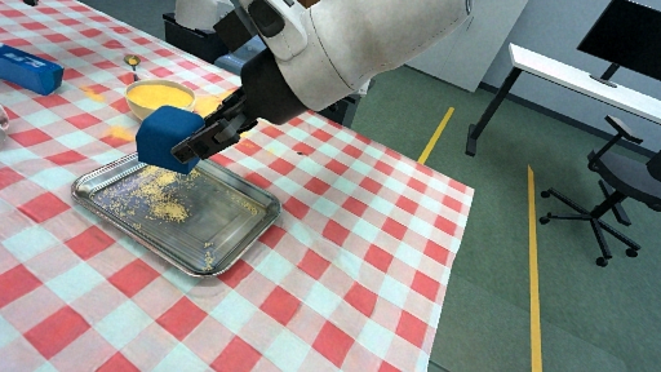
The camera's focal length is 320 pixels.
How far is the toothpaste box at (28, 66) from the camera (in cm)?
56.5
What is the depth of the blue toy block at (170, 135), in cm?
39.3
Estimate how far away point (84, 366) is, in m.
0.296
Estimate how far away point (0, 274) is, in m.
0.334
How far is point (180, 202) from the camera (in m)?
0.466
